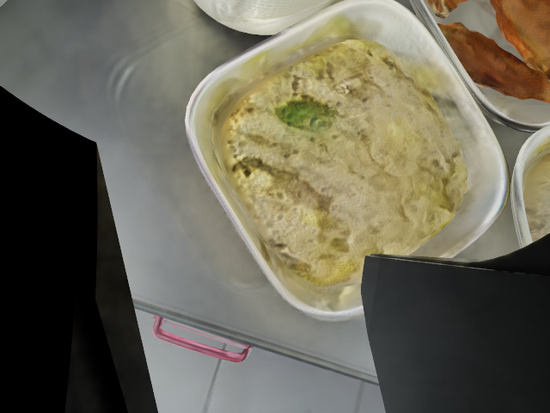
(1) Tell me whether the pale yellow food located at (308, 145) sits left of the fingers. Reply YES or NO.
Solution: NO
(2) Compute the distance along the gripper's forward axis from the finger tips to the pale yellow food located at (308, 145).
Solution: Measured along the approach axis, the fingertips are short of the pale yellow food located at (308, 145) by 14.9 cm.
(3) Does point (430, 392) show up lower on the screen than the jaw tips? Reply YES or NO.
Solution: YES.
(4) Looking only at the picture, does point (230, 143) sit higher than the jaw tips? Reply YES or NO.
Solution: YES.
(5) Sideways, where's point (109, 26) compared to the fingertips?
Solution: The horizontal offset in the image from the tool tip to point (109, 26) is 8.9 cm left.
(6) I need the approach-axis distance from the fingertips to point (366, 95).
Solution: Along the tool axis, point (366, 95) sits beyond the tool tip by 17.2 cm.
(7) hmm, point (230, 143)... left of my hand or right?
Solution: Relative to the end effector, point (230, 143) falls on the left.
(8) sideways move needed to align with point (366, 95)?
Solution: Taken left-right from the claw, point (366, 95) is located 5.8 cm right.
